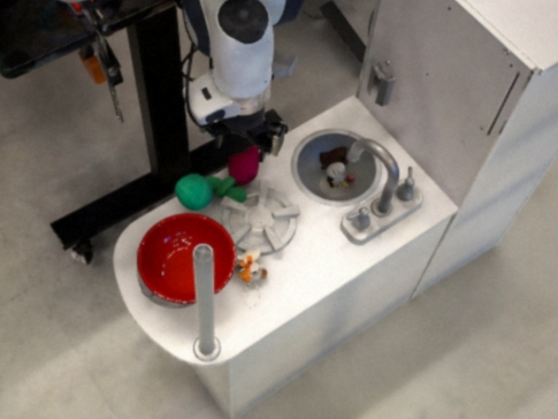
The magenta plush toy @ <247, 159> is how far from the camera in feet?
4.6 feet
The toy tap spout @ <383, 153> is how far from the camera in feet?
4.2 feet
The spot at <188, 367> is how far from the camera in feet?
5.5 feet
